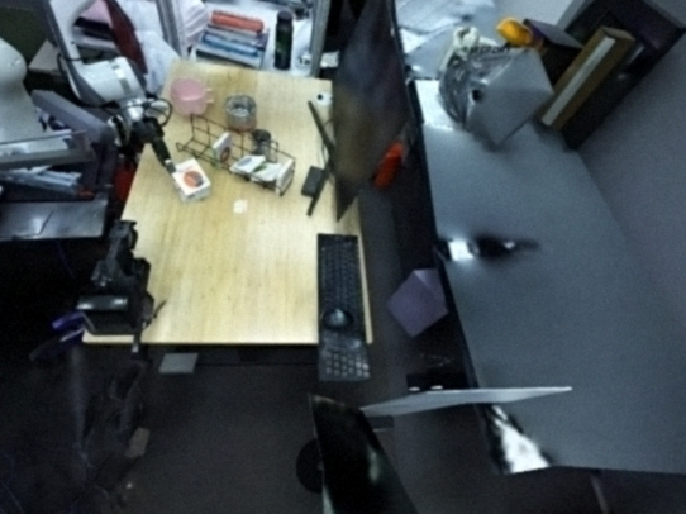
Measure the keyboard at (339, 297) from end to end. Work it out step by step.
Actual size ~ 43.4 cm
Endpoints: (337, 234), (344, 382)
Size in the image = sqrt((344 - 337)**2 + (382 - 234)**2) = 148 px
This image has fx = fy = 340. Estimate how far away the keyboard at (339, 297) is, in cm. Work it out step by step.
Distance from the camera = focal length * actual size / size in the image = 340 * 43.4 / 148 = 99.7 cm
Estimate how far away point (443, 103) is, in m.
1.72
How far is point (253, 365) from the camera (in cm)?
159.5
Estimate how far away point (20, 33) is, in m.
1.85
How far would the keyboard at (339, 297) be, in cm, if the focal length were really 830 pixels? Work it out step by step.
Distance from the camera = focal length * actual size / size in the image = 830 * 43.4 / 148 = 243.4 cm
